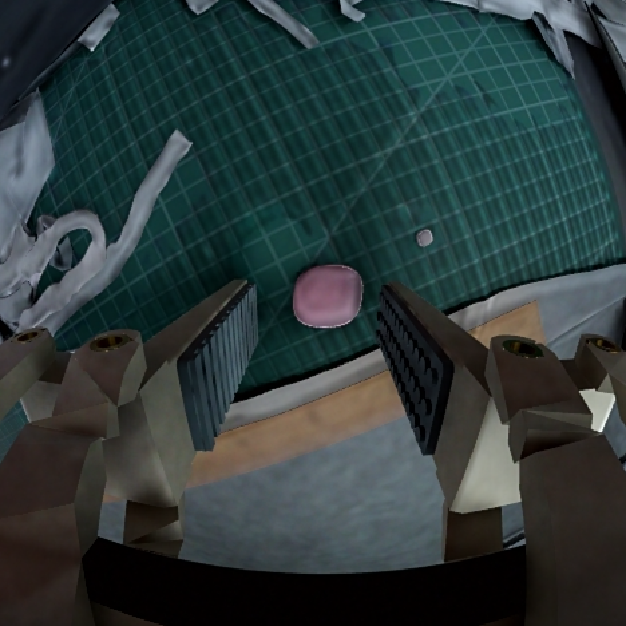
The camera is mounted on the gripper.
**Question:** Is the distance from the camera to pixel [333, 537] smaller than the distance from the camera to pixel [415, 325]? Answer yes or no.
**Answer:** no

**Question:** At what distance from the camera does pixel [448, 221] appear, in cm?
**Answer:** 11.0 centimetres

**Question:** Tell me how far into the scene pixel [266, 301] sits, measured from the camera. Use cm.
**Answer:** 11.9 centimetres

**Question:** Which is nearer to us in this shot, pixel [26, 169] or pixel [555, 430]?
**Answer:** pixel [555, 430]

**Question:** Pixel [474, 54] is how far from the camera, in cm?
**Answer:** 9.2 centimetres

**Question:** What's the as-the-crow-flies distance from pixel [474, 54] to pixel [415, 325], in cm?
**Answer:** 12.0 centimetres

